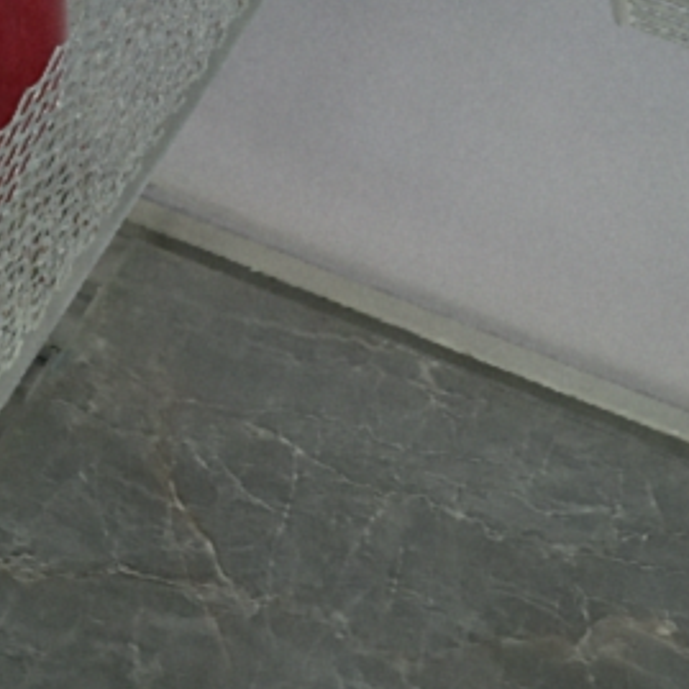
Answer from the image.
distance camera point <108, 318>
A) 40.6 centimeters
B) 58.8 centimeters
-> B
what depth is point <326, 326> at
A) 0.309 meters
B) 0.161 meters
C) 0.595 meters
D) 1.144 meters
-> C
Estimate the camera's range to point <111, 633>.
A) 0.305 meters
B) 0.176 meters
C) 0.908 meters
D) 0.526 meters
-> D
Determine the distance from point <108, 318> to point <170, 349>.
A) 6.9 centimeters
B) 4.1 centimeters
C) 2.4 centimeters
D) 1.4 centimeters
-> C
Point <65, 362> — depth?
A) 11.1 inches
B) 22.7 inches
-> B
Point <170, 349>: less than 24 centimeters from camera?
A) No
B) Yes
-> A
